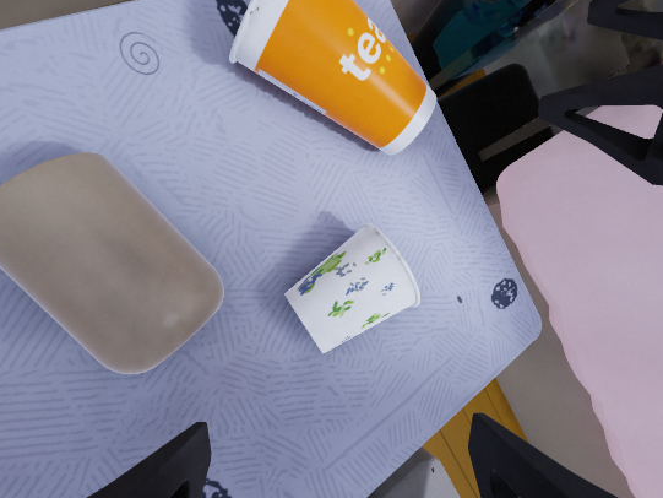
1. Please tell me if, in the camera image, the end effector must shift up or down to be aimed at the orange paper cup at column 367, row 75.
Up.
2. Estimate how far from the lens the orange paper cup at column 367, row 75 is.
~232 millimetres.
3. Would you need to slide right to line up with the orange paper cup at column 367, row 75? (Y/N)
Y.
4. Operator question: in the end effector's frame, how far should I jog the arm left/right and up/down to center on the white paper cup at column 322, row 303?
Left by 12 millimetres, down by 16 millimetres.
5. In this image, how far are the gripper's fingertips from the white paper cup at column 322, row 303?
~127 millimetres.
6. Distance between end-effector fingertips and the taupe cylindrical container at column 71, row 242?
~150 millimetres.
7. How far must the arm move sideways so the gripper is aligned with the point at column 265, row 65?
Left by 50 millimetres.
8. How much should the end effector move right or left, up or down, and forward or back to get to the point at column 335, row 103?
Left by 4 millimetres, up by 111 millimetres, forward by 185 millimetres.
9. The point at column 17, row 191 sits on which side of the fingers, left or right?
Left.
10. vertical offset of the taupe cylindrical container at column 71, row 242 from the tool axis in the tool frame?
Up by 40 millimetres.
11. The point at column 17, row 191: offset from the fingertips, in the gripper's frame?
Left by 145 millimetres, up by 63 millimetres, forward by 75 millimetres.
